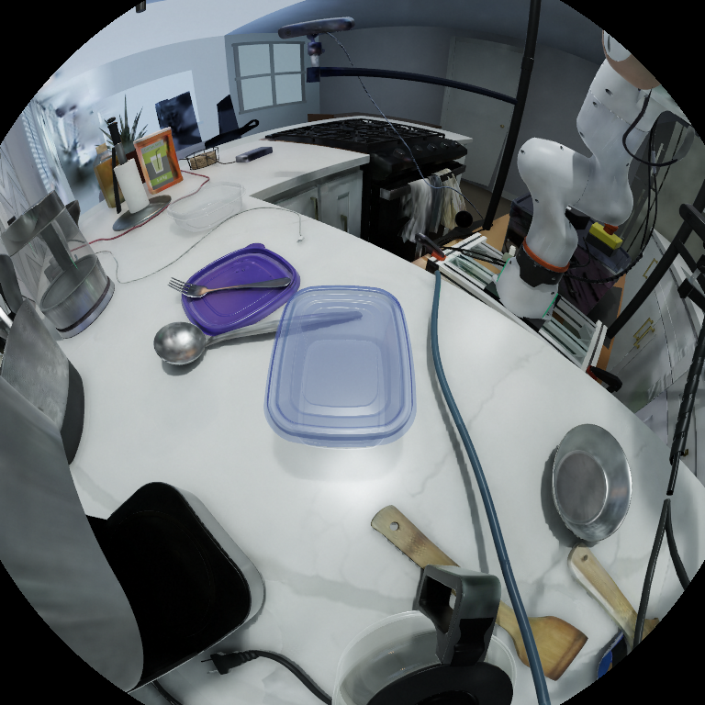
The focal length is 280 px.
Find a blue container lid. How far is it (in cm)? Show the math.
Position in the image: (326, 396)
Opposite edges: (269, 366), (414, 366)
Size in the image = 414 − 269 = 145 px
Real size ≈ 11.6 cm
Distance from the camera = focal length × real size / size in the image = 280 × 11.6 / 145 = 22.4 cm
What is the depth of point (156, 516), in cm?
16.2
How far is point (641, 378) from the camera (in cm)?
75.7
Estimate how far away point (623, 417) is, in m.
0.26
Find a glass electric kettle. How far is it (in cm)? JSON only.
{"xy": [63, 293], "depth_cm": 27.7}
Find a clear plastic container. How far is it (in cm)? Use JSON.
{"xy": [184, 208], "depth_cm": 53.6}
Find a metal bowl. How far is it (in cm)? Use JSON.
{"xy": [589, 493], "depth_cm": 20.8}
